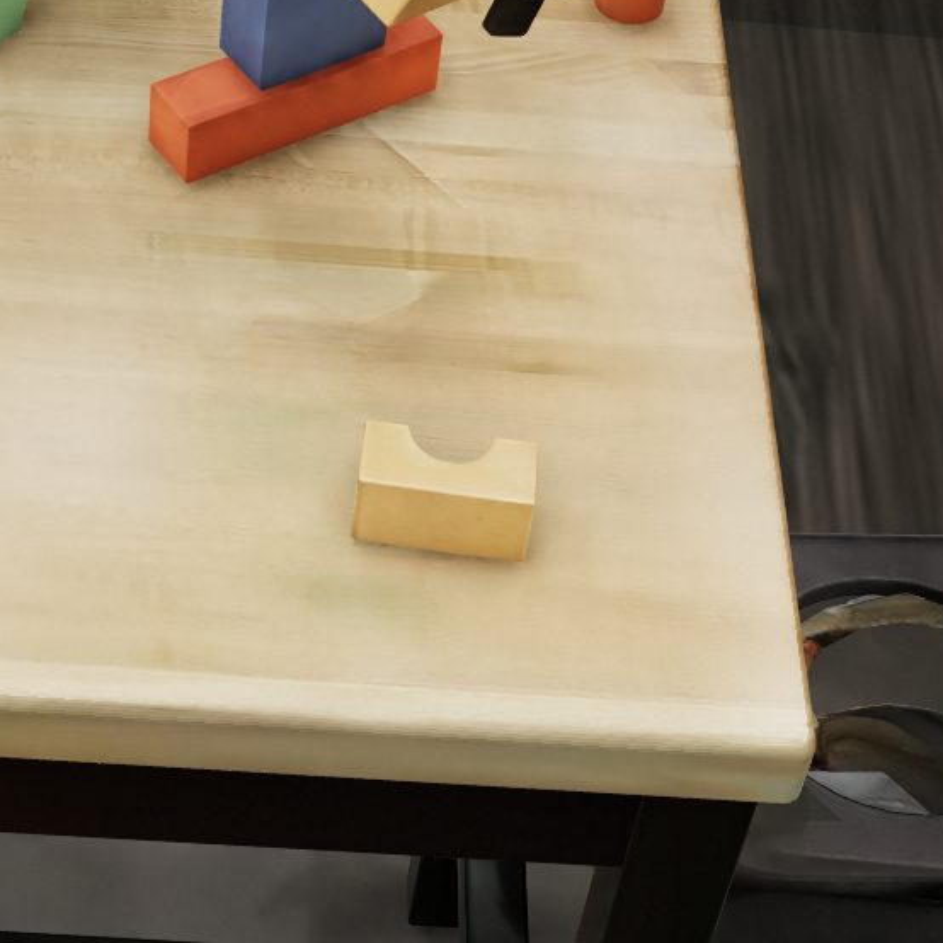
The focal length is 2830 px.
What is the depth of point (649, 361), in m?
1.319
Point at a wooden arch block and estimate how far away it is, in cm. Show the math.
Location: (485, 491)
Opposite edges: (357, 479), (534, 503)
Apparent size = sqrt((534 - 357)^2 + (503 - 479)^2) = 179 px
Physical size: about 7.6 cm
Depth = focal length * physical size / apparent size = 2830 * 7.6 / 179 = 120.2 cm
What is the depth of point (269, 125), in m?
1.375
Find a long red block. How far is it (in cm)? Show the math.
Location: (217, 133)
Opposite edges: (150, 141), (440, 32)
Apparent size = sqrt((440 - 150)^2 + (141 - 32)^2) = 310 px
Physical size: about 15.6 cm
Depth = focal length * physical size / apparent size = 2830 * 15.6 / 310 = 142.4 cm
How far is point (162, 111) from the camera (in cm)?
136.0
